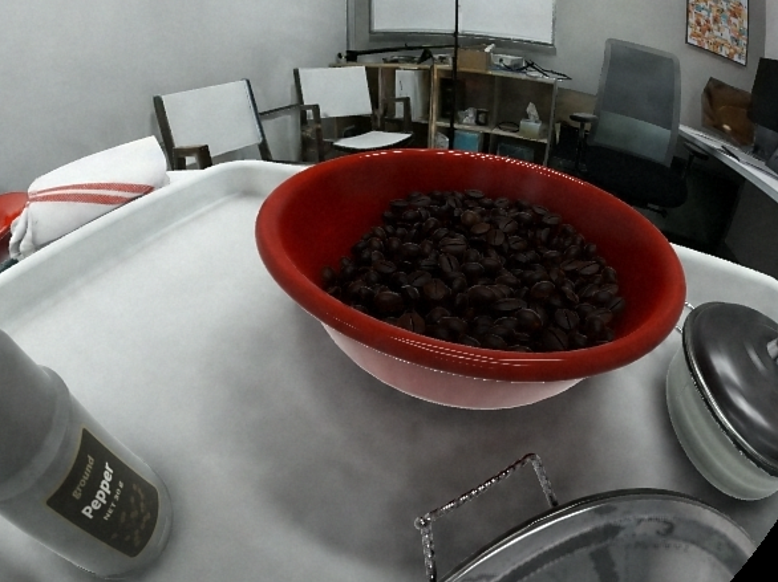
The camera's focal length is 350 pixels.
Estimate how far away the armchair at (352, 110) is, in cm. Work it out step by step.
True size ~ 57.6 cm
Endpoints: (300, 116), (410, 105)
Size in the image = sqrt((410 - 300)**2 + (116 - 105)**2) = 111 px
Distance = focal length * true size / size in the image = 350 * 57.6 / 111 = 181.6 cm
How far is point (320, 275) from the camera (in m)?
0.146
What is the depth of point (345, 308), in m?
0.073
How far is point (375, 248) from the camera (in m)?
0.166
